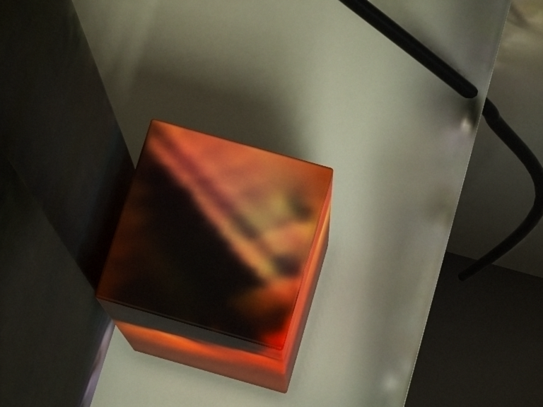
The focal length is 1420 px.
From the camera, how far is the cube located at x=200, y=264? Answer: In camera coordinates, the cube located at x=200, y=264 has a depth of 24.4 inches.
Let me know the depth of the spot at x=204, y=381. Answer: Looking through the camera, the spot at x=204, y=381 is about 29.7 inches away.
How far from the spot at x=527, y=42 is the cube located at x=200, y=264? Answer: The segment joining the cube located at x=200, y=264 and the spot at x=527, y=42 has a length of 16.4 inches.
Is the spot at x=527, y=42 at less than 18 inches from the camera? Answer: No.
Seen from the camera, which is farther off, the spot at x=267, y=360 or the spot at x=491, y=371? Answer: Comparing how far the spot at x=267, y=360 and the spot at x=491, y=371 are from the camera, the farther is the spot at x=491, y=371.
I'd like the distance from the camera to the spot at x=335, y=260. Answer: The spot at x=335, y=260 lies at roughly 30.3 inches from the camera.
If I'm looking through this camera, how far away is the spot at x=132, y=365? Answer: The spot at x=132, y=365 appears at a camera distance of 29.8 inches.
